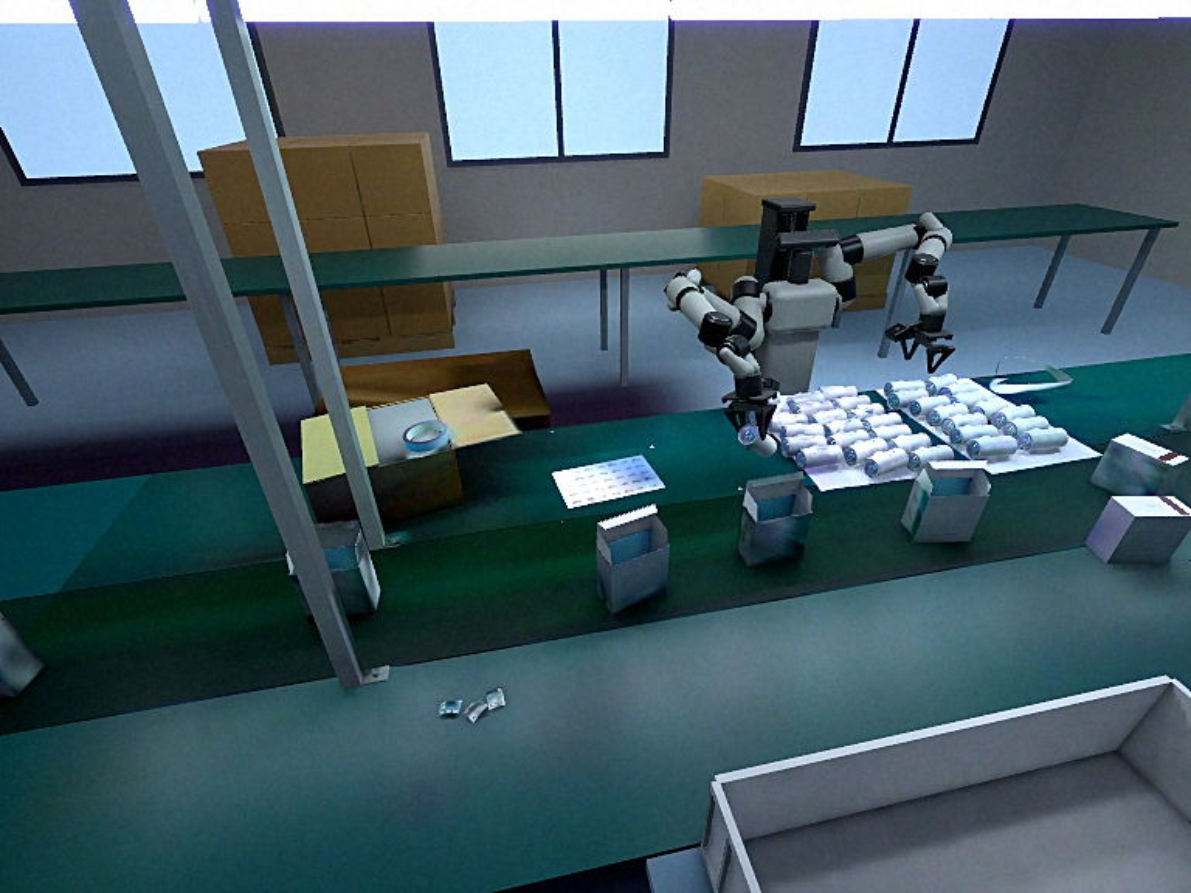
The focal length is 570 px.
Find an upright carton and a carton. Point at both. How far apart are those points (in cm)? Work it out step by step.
Upright carton: at (774, 534), depth ~ 105.4 cm
Carton: at (1156, 538), depth ~ 104.6 cm
Difference in the image plane ~ 69.4 cm
Depth difference = 105.4 - 104.6 = 0.8 cm
Straight-line distance = sqrt(difference in the image plane**2 + depth difference**2) = sqrt(69.4**2 + 0.8**2) = 69.4 cm
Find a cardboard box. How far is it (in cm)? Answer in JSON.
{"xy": [466, 406], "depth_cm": 134.0}
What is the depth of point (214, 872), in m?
0.681
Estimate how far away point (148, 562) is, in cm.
113.6
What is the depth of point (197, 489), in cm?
134.2
